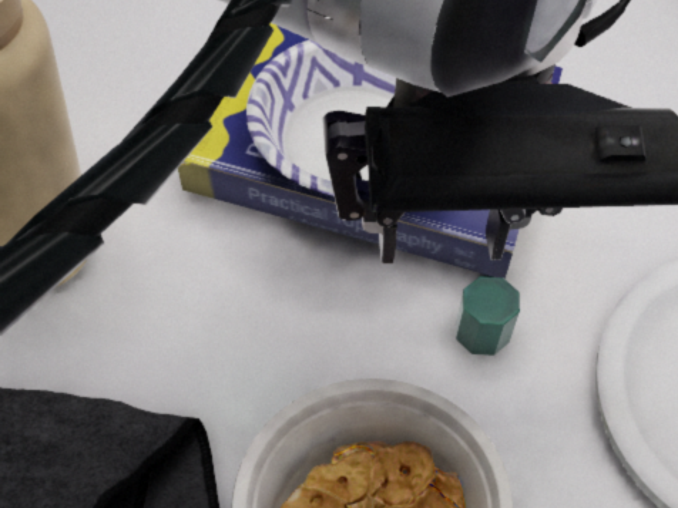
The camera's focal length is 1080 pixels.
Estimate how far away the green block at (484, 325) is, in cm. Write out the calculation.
True span ≈ 5.3 cm
Edges: (478, 354), (496, 277)
Span in the image = √((496 - 478)² + (354 - 277)²) = 79 px
Distance from the camera = focal length × true span / span in the image = 1080 × 5.3 / 79 = 72.5 cm
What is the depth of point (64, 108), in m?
0.636
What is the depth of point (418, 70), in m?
0.345
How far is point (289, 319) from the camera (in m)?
0.730
